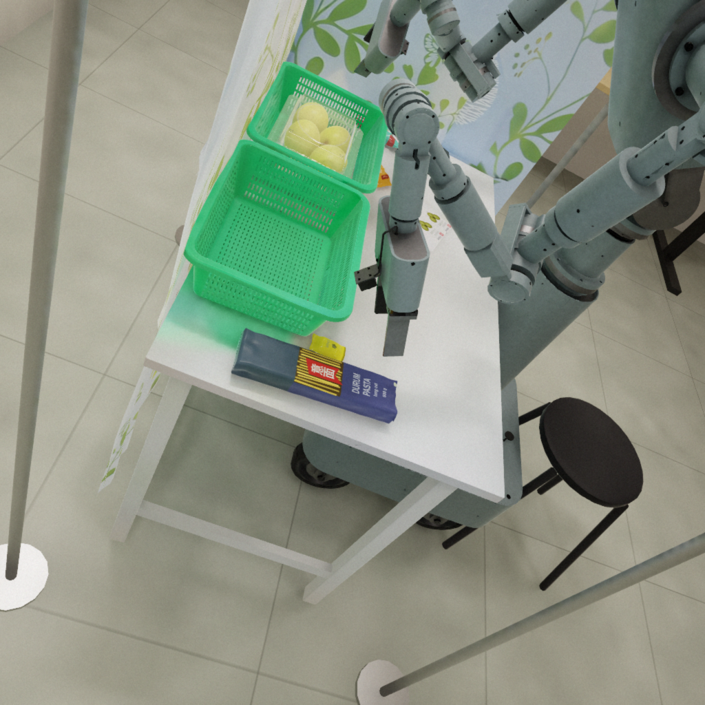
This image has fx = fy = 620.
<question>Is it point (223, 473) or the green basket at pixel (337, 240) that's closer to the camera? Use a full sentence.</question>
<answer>Of point (223, 473) and the green basket at pixel (337, 240), nearest the camera position is the green basket at pixel (337, 240).</answer>
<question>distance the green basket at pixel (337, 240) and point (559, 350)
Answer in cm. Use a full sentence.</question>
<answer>The vector from the green basket at pixel (337, 240) to point (559, 350) has a length of 177 cm.</answer>
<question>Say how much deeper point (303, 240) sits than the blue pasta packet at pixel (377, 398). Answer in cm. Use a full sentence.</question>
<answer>Taking the blue pasta packet at pixel (377, 398) as the reference, point (303, 240) is farther away by 21 cm.</answer>
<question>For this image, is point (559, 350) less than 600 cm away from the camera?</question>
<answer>Yep</answer>
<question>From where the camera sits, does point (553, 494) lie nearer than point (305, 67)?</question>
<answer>Nope</answer>
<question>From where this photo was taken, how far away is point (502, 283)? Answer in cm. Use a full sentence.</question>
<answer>Point (502, 283) appears at a camera distance of 95 cm.</answer>
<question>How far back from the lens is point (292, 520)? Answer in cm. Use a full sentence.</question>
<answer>The range from the camera to point (292, 520) is 165 cm.</answer>
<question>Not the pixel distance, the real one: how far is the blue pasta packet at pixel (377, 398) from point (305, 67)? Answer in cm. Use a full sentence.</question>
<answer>The direct distance between the blue pasta packet at pixel (377, 398) and point (305, 67) works out to 99 cm.</answer>
